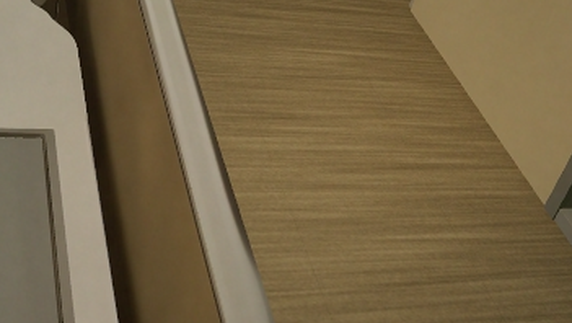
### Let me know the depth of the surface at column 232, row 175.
2.55 meters

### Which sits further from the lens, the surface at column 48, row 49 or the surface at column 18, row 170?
The surface at column 48, row 49

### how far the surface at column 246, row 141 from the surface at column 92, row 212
1.63 meters

